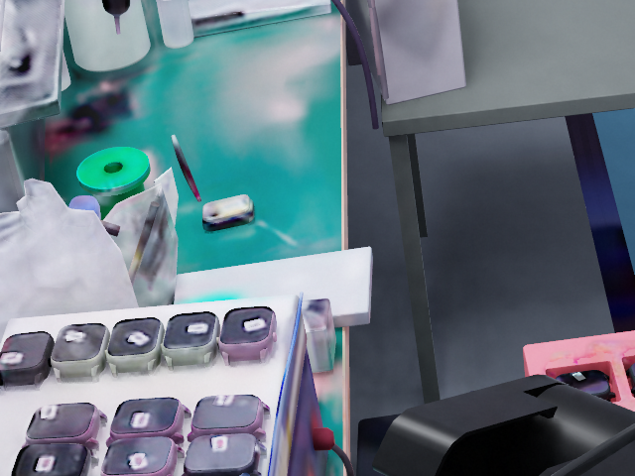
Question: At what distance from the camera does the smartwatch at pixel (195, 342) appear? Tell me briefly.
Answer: Roughly 3.8 feet.

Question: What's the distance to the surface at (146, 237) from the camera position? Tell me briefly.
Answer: Roughly 4.7 feet from the viewpoint.

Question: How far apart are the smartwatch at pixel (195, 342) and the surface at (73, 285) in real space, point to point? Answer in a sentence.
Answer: It comes to 0.5 feet.

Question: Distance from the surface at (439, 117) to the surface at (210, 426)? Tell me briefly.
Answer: 4.0 feet or so.

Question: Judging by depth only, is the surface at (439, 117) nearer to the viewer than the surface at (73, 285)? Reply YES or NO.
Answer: NO

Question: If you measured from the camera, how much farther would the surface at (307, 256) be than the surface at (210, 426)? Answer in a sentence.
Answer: I'd say 1.4 feet.

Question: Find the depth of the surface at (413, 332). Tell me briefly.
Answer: Around 8.7 feet.

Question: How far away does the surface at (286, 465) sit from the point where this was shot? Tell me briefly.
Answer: Maybe 3.6 feet.

